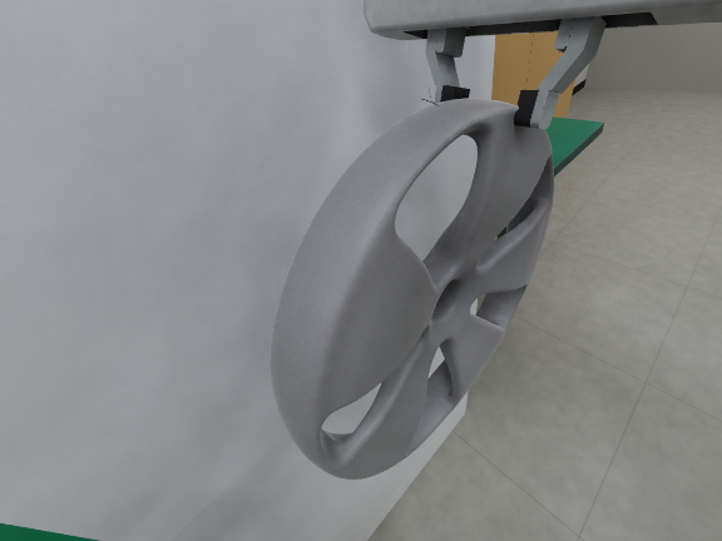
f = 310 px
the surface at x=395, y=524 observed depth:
95.7 cm.
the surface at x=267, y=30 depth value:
21.5 cm.
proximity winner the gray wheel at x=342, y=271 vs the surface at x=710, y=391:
The gray wheel at x=342, y=271.
